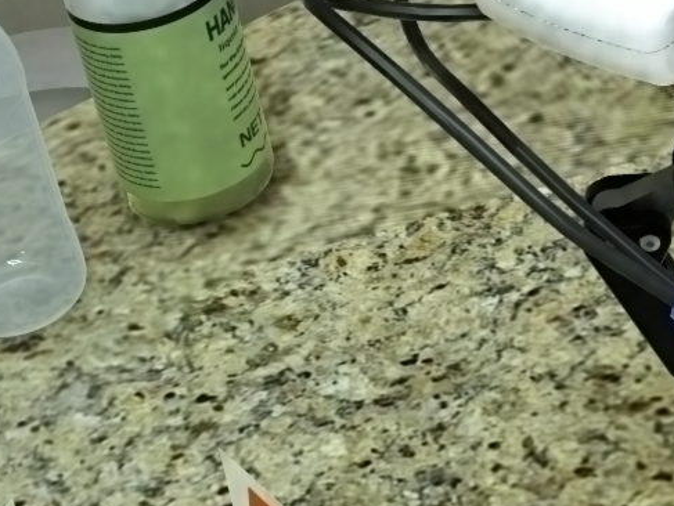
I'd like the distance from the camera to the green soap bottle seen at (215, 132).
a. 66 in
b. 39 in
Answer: b. 39 in
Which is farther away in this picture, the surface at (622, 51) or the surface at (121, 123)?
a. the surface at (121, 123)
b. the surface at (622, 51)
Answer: a. the surface at (121, 123)
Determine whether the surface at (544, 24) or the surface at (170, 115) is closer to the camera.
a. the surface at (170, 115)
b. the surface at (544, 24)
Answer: b. the surface at (544, 24)
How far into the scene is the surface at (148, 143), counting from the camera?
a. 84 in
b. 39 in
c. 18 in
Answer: b. 39 in
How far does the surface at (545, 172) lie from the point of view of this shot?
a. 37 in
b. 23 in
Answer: b. 23 in
